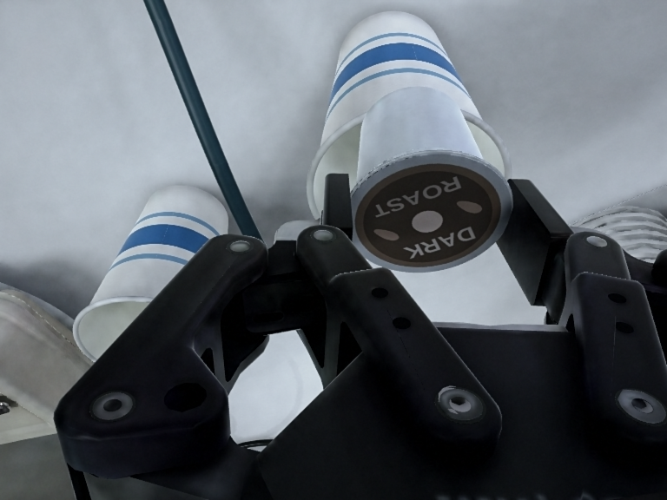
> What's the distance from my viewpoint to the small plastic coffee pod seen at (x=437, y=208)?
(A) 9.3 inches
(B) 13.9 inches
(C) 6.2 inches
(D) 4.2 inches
C
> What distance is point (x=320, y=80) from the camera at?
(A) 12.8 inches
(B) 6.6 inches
A
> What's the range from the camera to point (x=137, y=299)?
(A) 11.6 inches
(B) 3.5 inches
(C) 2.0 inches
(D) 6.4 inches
A
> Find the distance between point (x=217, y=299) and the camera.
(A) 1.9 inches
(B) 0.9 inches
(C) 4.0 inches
C
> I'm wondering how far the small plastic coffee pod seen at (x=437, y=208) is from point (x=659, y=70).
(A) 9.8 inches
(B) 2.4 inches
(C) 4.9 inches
A
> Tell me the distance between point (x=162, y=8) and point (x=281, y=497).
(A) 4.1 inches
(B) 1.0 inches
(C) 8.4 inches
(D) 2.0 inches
C
